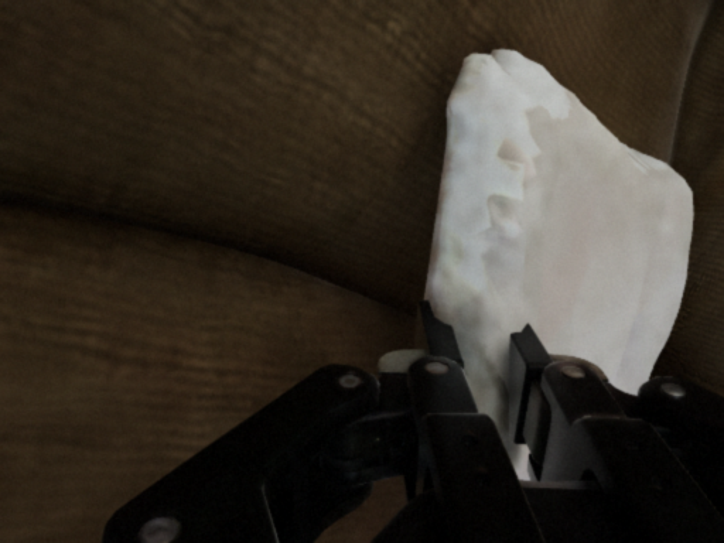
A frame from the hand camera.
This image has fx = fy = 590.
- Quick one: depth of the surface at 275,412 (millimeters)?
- Maybe 105 millimeters.
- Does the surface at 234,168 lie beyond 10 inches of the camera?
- nope
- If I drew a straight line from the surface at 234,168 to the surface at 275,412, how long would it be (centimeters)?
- 6.9 centimeters
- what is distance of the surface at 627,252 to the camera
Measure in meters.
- 0.224 meters, roughly.
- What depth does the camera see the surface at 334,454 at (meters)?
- Maybe 0.117 meters.
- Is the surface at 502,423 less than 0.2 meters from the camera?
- yep
